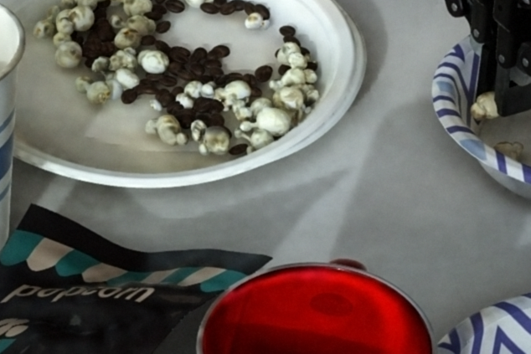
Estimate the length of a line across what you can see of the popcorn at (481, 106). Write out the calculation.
Physical size ~ 1.3 cm
Edges: (470, 108), (495, 104)
Apparent size = sqrt((495 - 470)**2 + (108 - 104)**2) = 25 px
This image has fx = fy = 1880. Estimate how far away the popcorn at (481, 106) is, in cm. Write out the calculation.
Distance from the camera = focal length * physical size / apparent size = 1880 * 1.3 / 25 = 97.8 cm
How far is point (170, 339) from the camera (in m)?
0.813
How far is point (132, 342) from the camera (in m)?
0.798
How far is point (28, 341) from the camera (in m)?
0.803
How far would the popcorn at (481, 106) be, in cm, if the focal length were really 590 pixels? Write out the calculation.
Distance from the camera = focal length * physical size / apparent size = 590 * 1.3 / 25 = 30.7 cm
